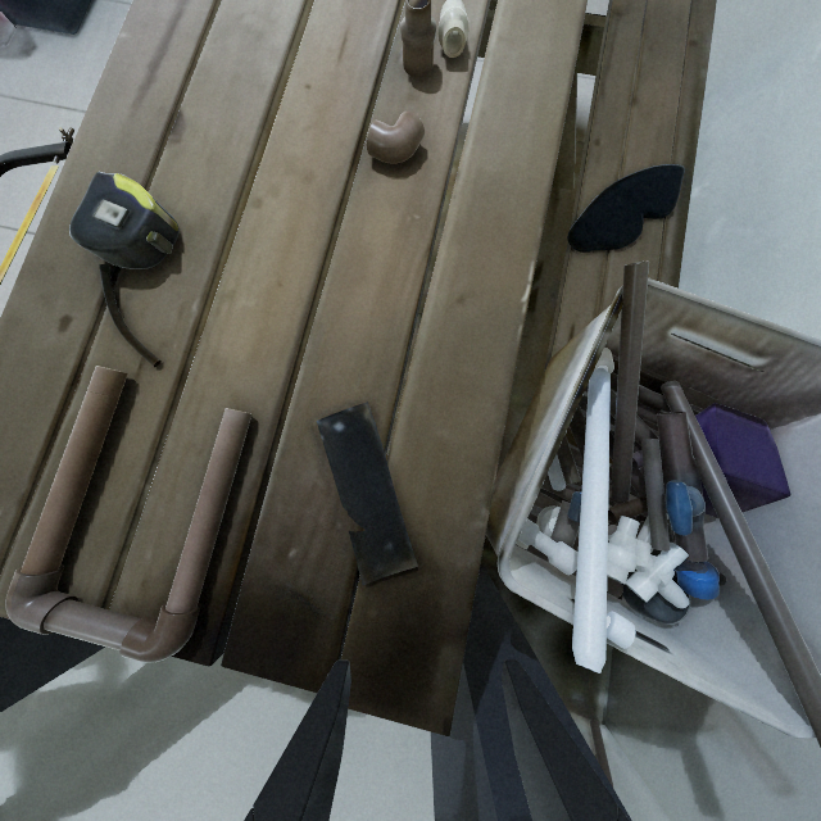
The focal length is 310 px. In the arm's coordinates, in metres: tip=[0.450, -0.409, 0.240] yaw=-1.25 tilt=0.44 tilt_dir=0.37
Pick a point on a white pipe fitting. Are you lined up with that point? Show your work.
White pipe fitting: at (627, 559)
Going straight down, the gripper lands at: (421, 534)
Error right in the picture ≈ 0.241 m
Error up in the picture ≈ -0.055 m
Picture right, in the arm's axes = (cos(yaw), sin(yaw)) = (cos(-1.25), sin(-1.25)) = (0.315, -0.949)
Picture up, in the arm's axes = (-sin(yaw), cos(yaw)) = (0.949, 0.315)
Move = error right · picture right + error up · picture up = 0.241 · (0.315, -0.949) + (-0.055) · (0.949, 0.315) = (0.024, -0.246) m
Goal = tip + move = (0.450, -0.409) + (0.024, -0.246) = (0.474, -0.655) m
Length of the move = √(0.024² + (-0.246)²) = 0.247 m
Lined up (within 0.02 m)? 0.247 ≥ 0.02, so no
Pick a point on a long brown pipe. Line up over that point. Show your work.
Long brown pipe: at (734, 526)
Going straight down, the gripper lands at: (421, 534)
Error right in the picture ≈ 0.332 m
Error up in the picture ≈ -0.009 m, after correcting for the viewing angle (in raw pixels, the point is above the landing spot)
Picture right, in the arm's axes = (cos(yaw), sin(yaw)) = (cos(-1.25), sin(-1.25)) = (0.315, -0.949)
Picture up, in the arm's axes = (-sin(yaw), cos(yaw)) = (0.949, 0.315)
Move = error right · picture right + error up · picture up = 0.332 · (0.315, -0.949) + (-0.009) · (0.949, 0.315) = (0.096, -0.318) m
Goal = tip + move = (0.450, -0.409) + (0.096, -0.318) = (0.546, -0.727) m
Length of the move = √(0.096² + (-0.318)²) = 0.332 m
Lined up before the move (within 0.02 m)? 0.332 ≥ 0.02, so no
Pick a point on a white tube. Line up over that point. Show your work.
White tube: at (608, 626)
Going straight down, the gripper lands at: (421, 534)
Error right in the picture ≈ 0.163 m
Error up in the picture ≈ -0.081 m
Picture right, in the arm's axes = (cos(yaw), sin(yaw)) = (cos(-1.25), sin(-1.25)) = (0.315, -0.949)
Picture up, in the arm's axes = (-sin(yaw), cos(yaw)) = (0.949, 0.315)
Move = error right · picture right + error up · picture up = 0.163 · (0.315, -0.949) + (-0.081) · (0.949, 0.315) = (-0.026, -0.180) m
Goal = tip + move = (0.450, -0.409) + (-0.026, -0.180) = (0.424, -0.589) m
Length of the move = √((-0.026)² + (-0.180)²) = 0.182 m
Lined up before the move (within 0.02 m)? 0.182 ≥ 0.02, so no
